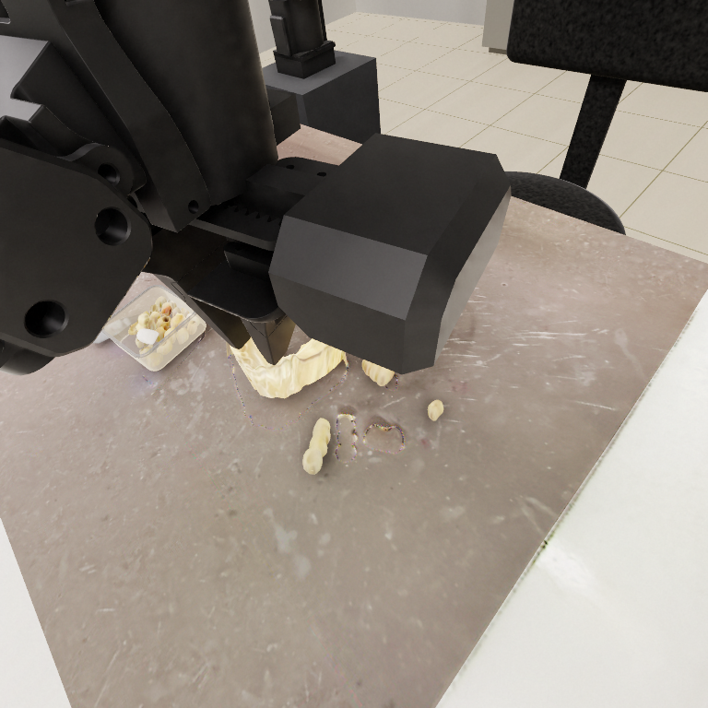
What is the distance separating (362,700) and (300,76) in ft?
2.128

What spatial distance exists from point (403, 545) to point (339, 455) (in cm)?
5.1

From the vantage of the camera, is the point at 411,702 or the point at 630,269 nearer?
the point at 411,702

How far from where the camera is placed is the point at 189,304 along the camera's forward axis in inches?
6.63

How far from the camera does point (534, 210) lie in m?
0.296

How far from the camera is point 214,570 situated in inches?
6.88

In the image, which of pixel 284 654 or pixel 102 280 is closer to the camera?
pixel 102 280

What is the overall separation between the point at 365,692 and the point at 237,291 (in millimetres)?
150

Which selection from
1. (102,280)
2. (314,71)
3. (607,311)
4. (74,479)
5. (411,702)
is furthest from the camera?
(314,71)

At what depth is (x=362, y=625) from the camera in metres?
0.156

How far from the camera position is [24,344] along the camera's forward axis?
60 millimetres

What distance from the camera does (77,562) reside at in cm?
18.4

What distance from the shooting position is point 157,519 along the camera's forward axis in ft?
0.629

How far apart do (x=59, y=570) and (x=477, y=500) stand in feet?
0.644

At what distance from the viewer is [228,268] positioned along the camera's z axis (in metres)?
0.124

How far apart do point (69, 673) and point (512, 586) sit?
18.2 centimetres

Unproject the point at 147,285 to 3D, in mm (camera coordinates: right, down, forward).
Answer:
(-159, -53, 303)

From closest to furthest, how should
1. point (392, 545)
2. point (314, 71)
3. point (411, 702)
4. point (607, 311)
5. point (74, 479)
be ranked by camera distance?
point (411, 702), point (392, 545), point (74, 479), point (607, 311), point (314, 71)

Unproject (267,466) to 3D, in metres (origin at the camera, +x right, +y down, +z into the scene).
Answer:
(-0.044, 0.058, 0.201)

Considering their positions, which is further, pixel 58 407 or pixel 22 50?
pixel 58 407

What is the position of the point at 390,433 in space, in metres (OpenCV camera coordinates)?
(0.019, 0.041, 0.204)

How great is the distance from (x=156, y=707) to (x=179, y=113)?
20.0cm

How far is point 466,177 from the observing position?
0.296 feet
